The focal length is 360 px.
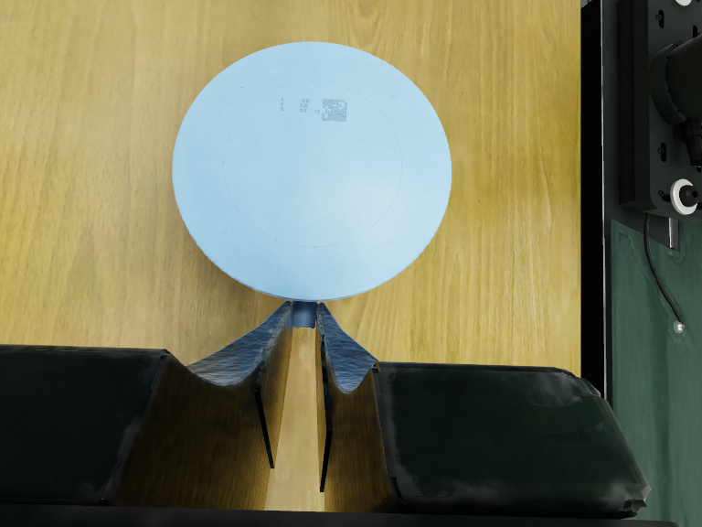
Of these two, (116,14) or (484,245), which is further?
(484,245)

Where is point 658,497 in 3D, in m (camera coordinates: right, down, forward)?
(0.224, 0.172, 0.289)

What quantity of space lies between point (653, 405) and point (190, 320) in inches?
13.36

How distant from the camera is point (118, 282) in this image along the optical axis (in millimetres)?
166

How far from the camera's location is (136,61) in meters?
0.178

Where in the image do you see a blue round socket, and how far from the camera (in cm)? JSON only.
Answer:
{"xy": [280, 170], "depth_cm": 13.3}

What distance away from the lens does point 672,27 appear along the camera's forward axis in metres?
0.313

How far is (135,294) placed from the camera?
0.554ft

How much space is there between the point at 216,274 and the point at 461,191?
0.167m

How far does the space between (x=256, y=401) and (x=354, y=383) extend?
1.04 inches

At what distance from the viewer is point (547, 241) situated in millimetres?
277

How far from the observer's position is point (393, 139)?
140 millimetres

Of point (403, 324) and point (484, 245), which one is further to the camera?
point (484, 245)

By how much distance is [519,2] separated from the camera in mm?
289

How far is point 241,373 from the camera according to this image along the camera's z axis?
66 mm

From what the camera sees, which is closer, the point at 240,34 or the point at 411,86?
the point at 411,86

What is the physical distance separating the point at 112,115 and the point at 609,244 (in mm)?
345

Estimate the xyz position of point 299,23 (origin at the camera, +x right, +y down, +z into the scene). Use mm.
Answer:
(-32, -144, 216)
